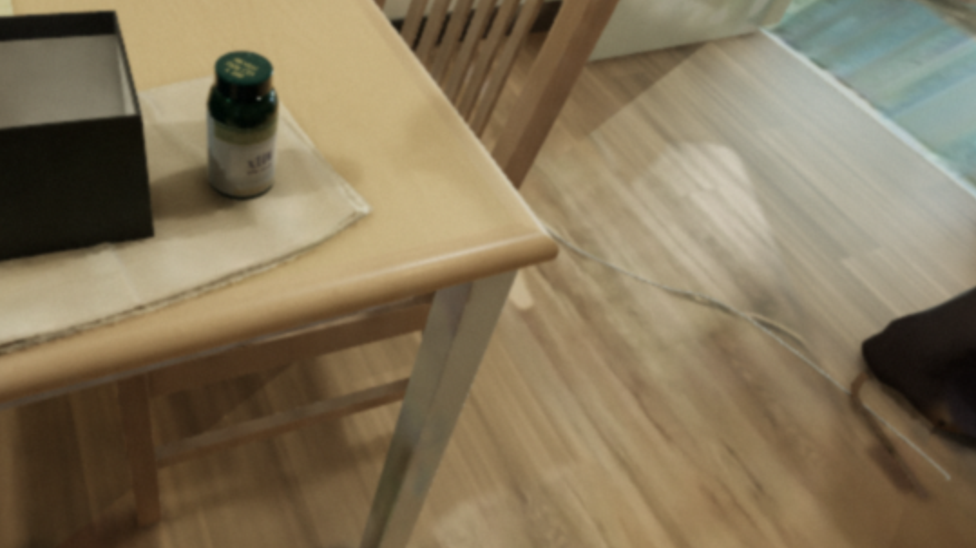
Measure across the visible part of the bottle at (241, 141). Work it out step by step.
True span ≈ 5.0 cm
Edge pixels: (206, 141), (277, 141)
Span in the image = 277 − 206 = 71 px
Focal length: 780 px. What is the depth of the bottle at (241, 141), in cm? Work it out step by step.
Distance from the camera = focal length × true span ÷ span in the image = 780 × 5.0 ÷ 71 = 54.9 cm
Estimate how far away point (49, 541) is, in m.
1.130
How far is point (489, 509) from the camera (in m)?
1.267
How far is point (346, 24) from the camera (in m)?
0.798
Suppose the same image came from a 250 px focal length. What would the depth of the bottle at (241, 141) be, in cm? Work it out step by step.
Distance from the camera = focal length × true span ÷ span in the image = 250 × 5.0 ÷ 71 = 17.6 cm
